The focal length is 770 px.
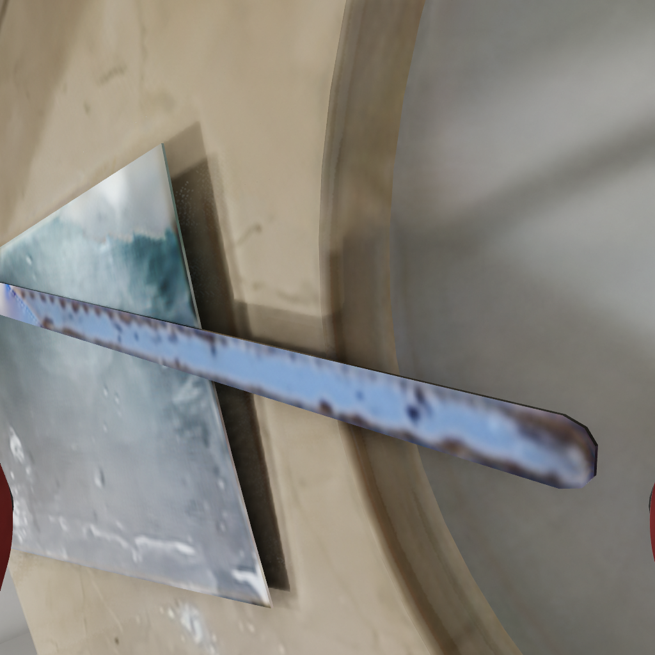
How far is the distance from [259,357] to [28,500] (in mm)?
193

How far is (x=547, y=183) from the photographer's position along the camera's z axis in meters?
0.212

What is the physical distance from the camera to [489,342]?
0.702ft

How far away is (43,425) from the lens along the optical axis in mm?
294

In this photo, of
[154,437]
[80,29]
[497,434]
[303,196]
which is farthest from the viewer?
[80,29]

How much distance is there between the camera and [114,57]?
0.785 feet

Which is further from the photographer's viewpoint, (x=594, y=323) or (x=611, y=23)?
(x=594, y=323)

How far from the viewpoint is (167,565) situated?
0.245 metres

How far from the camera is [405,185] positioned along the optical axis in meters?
0.196

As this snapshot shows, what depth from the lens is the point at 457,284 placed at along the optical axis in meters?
0.209

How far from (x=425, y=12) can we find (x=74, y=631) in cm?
28.5

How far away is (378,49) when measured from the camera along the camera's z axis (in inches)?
6.80

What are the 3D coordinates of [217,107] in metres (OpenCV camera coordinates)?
(-0.029, -0.058, 0.203)

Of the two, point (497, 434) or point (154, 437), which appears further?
point (154, 437)

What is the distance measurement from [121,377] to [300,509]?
3.01 inches

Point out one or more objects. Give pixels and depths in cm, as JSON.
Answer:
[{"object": "blue hacksaw blade", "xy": [389, 402], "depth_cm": 15.6}]

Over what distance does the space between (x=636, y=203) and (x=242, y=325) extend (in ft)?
0.385

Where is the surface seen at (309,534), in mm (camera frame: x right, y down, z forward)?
(-5, 54, 199)
